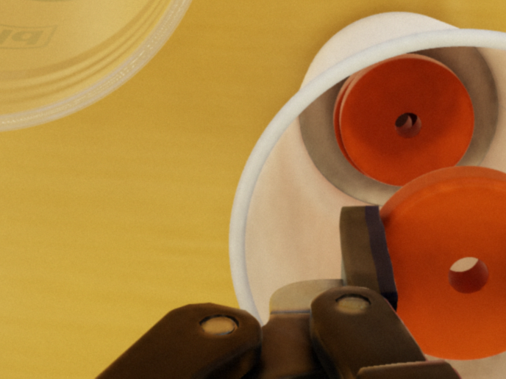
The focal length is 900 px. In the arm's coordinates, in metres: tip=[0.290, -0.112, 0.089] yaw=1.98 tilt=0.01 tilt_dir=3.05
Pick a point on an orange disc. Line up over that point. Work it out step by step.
Orange disc: pixel (411, 72)
Going straight down, the gripper lands at: (400, 105)
Gap right in the image ≈ 0.000 m
Gap up in the image ≈ 0.014 m
Image right, in the arm's axes = (cos(yaw), sin(yaw)) = (cos(1.98), sin(1.98)) = (-0.398, 0.917)
Image up, in the arm's axes = (-sin(yaw), cos(yaw)) = (-0.917, -0.398)
Move = gap right · image right + gap up · image up = 0.000 · (-0.398, 0.917) + 0.014 · (-0.917, -0.398) = (-0.013, -0.006) m
New position = tip + move = (0.290, -0.112) + (-0.013, -0.006) = (0.277, -0.118) m
Length of the move = √((-0.013)² + (-0.006)²) = 0.014 m
Lined up before the move (within 0.02 m)? 0.014 < 0.02, so yes
